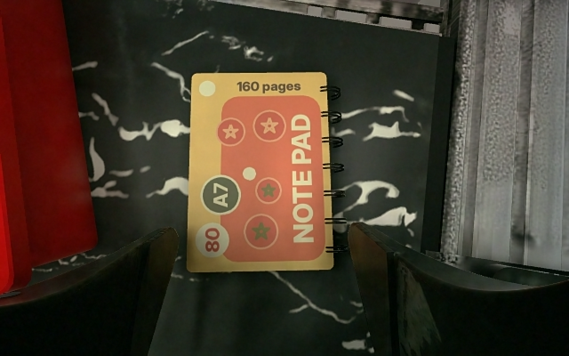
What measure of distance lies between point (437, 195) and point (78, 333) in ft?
0.59

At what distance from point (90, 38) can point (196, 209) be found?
0.13 m

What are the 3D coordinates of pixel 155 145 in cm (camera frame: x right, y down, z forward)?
(-7.5, -1.9, 17.4)

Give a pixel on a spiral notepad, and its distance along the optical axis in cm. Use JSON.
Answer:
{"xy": [255, 186], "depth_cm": 16.0}

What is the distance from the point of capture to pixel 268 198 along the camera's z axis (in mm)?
159

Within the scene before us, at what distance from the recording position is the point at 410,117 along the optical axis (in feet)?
0.59

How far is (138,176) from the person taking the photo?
171 mm

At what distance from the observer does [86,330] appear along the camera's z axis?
85 millimetres

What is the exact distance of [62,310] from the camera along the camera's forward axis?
76mm

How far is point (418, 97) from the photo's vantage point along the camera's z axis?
7.12 inches

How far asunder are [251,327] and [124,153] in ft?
0.40

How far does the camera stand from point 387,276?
0.10m

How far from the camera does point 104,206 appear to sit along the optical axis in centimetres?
16.9

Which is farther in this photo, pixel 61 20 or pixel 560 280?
pixel 61 20

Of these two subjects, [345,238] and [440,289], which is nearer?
[440,289]

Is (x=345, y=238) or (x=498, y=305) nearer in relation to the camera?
(x=498, y=305)

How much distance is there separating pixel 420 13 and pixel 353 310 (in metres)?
0.19

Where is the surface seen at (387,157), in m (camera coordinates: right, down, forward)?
(0.060, -0.012, 0.175)
